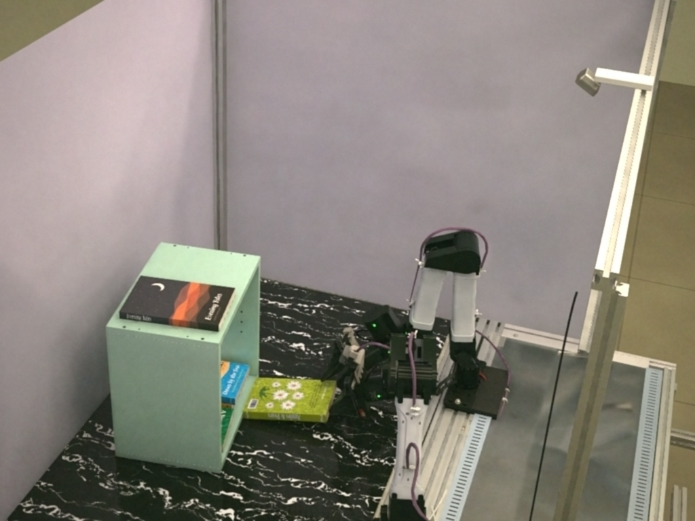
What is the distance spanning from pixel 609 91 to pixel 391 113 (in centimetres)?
53.6

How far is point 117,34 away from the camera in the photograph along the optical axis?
2.237 metres

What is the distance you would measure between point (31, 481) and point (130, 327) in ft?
1.372

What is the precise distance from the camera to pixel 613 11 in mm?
2401

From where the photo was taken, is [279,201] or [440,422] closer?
[440,422]

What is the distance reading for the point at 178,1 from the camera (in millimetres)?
2492

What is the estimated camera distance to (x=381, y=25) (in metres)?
2.586

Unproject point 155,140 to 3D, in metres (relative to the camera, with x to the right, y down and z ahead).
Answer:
(-0.453, -0.284, 2.523)

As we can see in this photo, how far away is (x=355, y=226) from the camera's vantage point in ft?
9.484

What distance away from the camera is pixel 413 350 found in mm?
2128

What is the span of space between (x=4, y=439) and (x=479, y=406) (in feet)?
3.563

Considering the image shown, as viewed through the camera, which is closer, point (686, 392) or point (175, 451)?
point (175, 451)

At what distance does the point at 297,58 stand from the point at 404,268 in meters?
0.637

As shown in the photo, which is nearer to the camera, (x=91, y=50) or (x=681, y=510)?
(x=91, y=50)

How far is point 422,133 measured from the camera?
8.841 feet

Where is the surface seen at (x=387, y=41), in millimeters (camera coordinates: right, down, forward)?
(96, -532, 2602)

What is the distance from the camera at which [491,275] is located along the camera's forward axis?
111.69 inches
